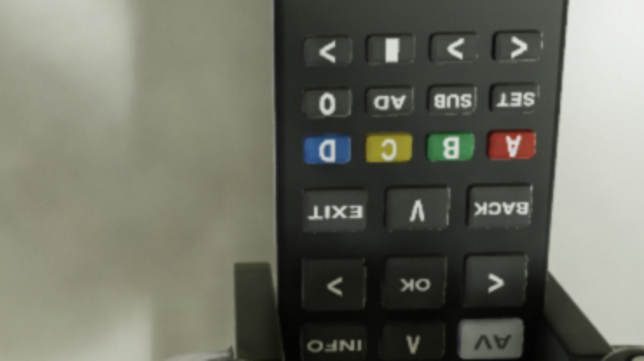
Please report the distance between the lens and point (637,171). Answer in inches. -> It's 8.0 in away.
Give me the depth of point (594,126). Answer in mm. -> The camera is 200 mm from point (594,126).
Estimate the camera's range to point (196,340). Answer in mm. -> Maybe 209 mm.
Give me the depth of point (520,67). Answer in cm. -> It's roughly 13.5 cm from the lens.
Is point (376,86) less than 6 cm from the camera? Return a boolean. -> false
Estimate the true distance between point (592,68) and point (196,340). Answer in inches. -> roughly 4.1 in
